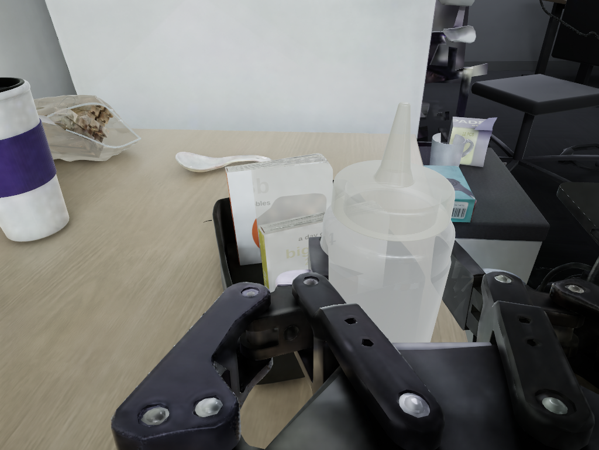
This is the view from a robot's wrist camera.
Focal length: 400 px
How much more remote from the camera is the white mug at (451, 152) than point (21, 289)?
around 0.504 m
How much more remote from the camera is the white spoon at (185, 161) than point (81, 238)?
around 0.139 m
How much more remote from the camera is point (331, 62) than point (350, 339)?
around 0.629 m
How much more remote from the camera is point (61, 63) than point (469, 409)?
around 0.815 m
